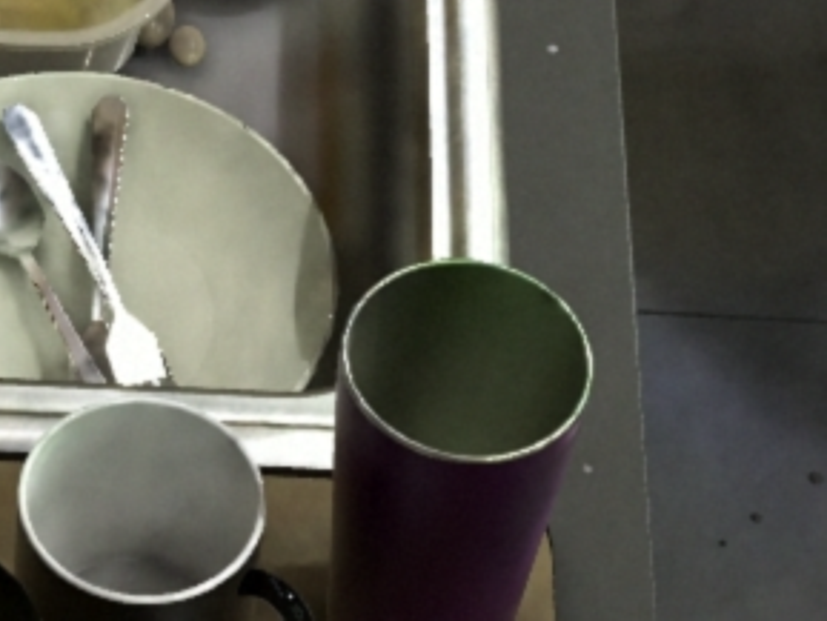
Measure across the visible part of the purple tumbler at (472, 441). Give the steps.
Actual size: about 7.9 cm
Endpoints: (334, 436), (575, 445)
Apparent size = sqrt((575 - 334)^2 + (445 - 436)^2) = 241 px
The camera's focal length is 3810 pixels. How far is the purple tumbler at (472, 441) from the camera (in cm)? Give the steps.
Depth = focal length * actual size / apparent size = 3810 * 7.9 / 241 = 124.9 cm
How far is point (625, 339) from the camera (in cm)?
145.8
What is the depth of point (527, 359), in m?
1.285
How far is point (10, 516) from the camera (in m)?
1.384
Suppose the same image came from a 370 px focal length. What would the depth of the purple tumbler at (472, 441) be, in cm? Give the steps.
Depth = focal length * actual size / apparent size = 370 * 7.9 / 241 = 12.1 cm
